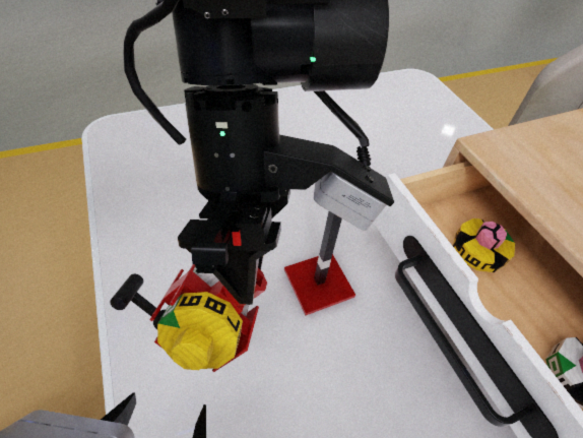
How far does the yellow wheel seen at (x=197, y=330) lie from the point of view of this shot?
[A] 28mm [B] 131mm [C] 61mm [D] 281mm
D

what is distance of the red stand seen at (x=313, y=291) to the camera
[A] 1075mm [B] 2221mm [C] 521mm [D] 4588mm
C

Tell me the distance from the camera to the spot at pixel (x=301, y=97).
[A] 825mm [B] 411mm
A

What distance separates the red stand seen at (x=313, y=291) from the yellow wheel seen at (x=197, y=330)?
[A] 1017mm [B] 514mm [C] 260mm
C

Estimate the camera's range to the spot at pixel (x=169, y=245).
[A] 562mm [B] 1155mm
A

